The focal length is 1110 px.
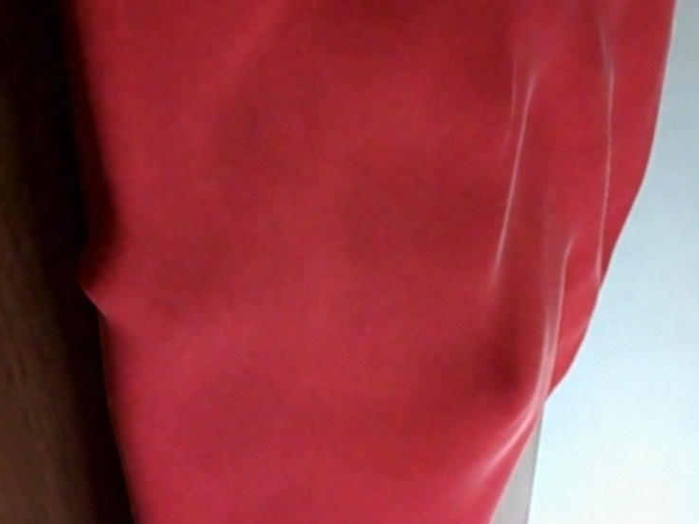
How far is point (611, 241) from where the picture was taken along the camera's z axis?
0.214 meters

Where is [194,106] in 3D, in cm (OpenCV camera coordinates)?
(-1.5, -1.5, 11.0)

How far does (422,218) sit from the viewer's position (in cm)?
13.2

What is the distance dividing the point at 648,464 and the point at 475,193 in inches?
25.95

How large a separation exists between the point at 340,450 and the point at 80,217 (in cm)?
4.6

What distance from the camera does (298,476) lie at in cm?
14.4

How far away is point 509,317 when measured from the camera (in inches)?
5.92

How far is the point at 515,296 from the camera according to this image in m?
0.152

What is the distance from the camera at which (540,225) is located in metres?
0.161

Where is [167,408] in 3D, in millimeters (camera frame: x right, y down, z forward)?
(-21, 17, 124)

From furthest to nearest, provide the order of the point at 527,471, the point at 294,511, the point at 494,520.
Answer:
the point at 527,471 > the point at 494,520 > the point at 294,511

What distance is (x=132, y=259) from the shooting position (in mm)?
112

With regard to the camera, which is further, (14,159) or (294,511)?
(294,511)

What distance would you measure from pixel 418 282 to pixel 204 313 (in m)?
0.030

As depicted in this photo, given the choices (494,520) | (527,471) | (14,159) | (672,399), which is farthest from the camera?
(527,471)

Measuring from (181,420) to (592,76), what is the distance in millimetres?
78

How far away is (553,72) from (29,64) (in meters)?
0.070

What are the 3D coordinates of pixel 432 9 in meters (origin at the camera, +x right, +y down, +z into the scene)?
(0.009, -0.028, 0.123)

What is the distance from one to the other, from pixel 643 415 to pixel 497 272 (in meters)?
0.606

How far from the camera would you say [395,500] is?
0.155m

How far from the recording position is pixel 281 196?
12.1 cm

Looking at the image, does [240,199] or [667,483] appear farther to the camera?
[667,483]

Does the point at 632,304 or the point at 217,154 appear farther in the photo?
the point at 632,304
